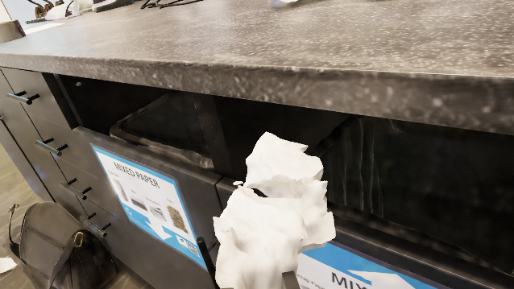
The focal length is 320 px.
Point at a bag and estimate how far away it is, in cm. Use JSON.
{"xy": [56, 233], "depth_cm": 111.9}
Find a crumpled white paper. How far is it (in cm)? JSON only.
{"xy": [274, 225], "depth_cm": 18.7}
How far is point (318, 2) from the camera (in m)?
0.466
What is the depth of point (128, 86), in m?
0.795
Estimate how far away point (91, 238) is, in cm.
112.2
